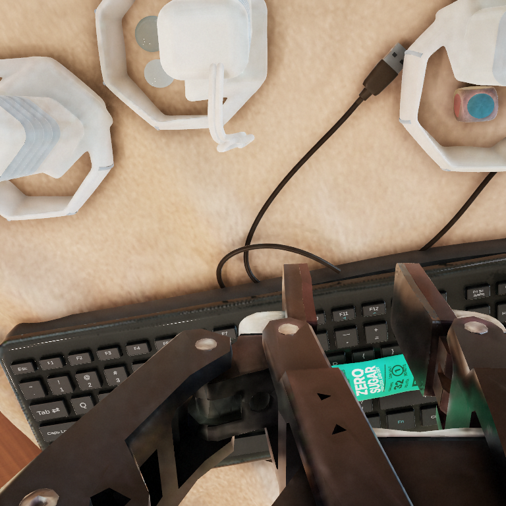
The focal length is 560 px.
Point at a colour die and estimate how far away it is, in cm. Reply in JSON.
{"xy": [472, 103], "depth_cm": 31.3}
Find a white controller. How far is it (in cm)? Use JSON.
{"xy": [64, 110], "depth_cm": 28.9}
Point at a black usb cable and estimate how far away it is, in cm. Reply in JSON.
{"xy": [388, 75], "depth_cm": 31.9}
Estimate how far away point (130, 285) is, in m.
0.374
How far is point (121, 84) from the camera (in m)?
0.317
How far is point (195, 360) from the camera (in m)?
0.112
